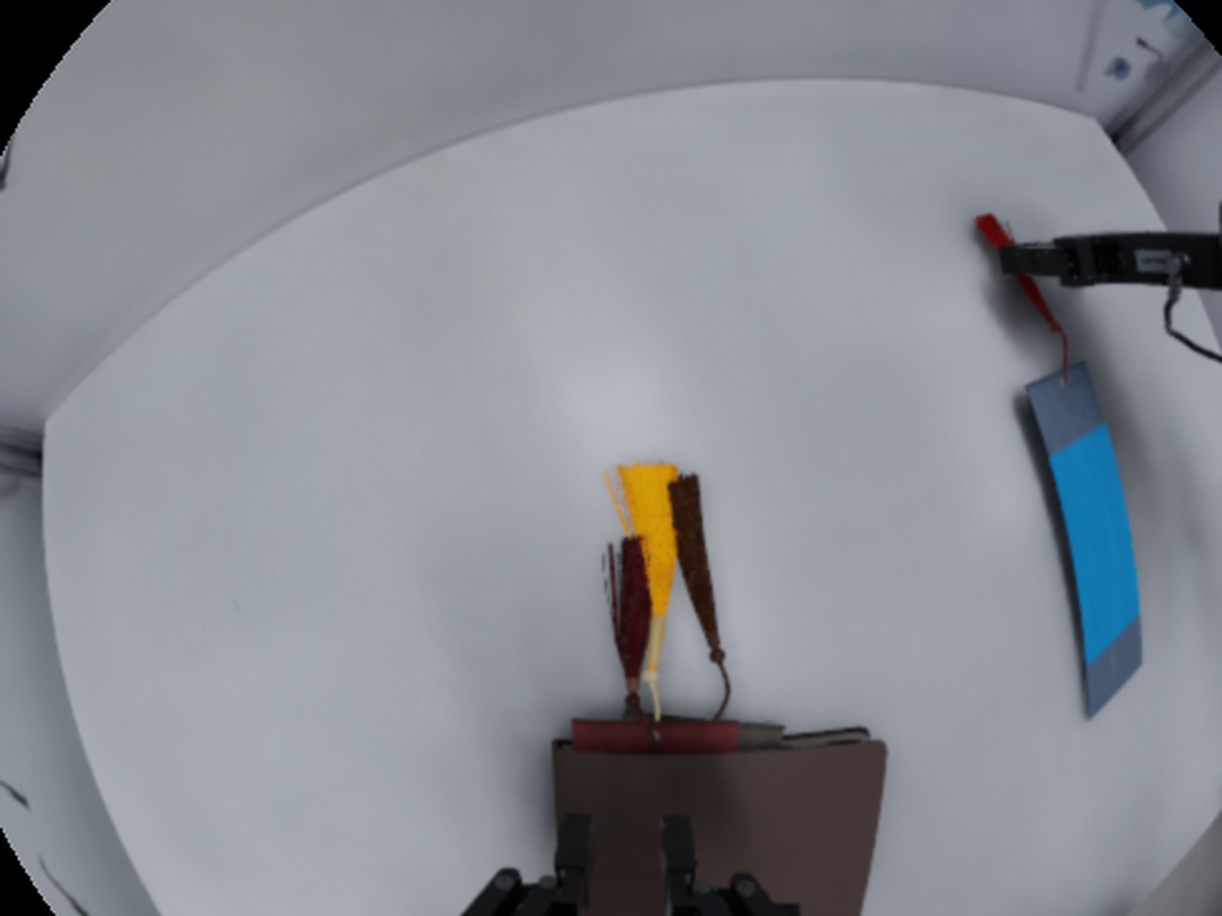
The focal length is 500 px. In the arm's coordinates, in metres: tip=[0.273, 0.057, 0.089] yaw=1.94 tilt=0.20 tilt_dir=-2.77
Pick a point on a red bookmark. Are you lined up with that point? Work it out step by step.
Red bookmark: at (633, 603)
Spot straight below the gripper: (632, 741)
Offset right in the image ≈ 0.001 m
Offset up in the image ≈ 0.060 m
Image right, in the arm's axes = (cos(yaw), sin(yaw)) = (cos(1.94), sin(1.94)) = (-0.361, 0.933)
Image up, in the arm's axes = (-sin(yaw), cos(yaw)) = (-0.933, -0.361)
Move = offset right * image right + offset up * image up = 0.001 * (-0.361, 0.933) + 0.060 * (-0.933, -0.361) = (-0.056, -0.021) m
Goal = tip + move = (0.273, 0.057) + (-0.056, -0.021) = (0.217, 0.036) m
Length of the move = sqrt((-0.056)^2 + (-0.021)^2) = 0.060 m
Lined up (within 0.02 m)? 0.060 >= 0.02, so no
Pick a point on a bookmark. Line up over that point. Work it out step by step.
Bookmark: at (1110, 663)
Spot straight below the gripper: (632, 741)
Offset right in the image ≈ 0.292 m
Offset up in the image ≈ -0.002 m
Image right, in the arm's axes = (cos(yaw), sin(yaw)) = (cos(1.94), sin(1.94)) = (-0.361, 0.933)
Image up, in the arm's axes = (-sin(yaw), cos(yaw)) = (-0.933, -0.361)
Move = offset right * image right + offset up * image up = 0.292 * (-0.361, 0.933) + (-0.002) * (-0.933, -0.361) = (-0.104, 0.273) m
Goal = tip + move = (0.273, 0.057) + (-0.104, 0.273) = (0.169, 0.330) m
Length of the move = sqrt((-0.104)^2 + 0.273^2) = 0.292 m
Lined up to begin with (within 0.02 m)? 0.292 >= 0.02, so no
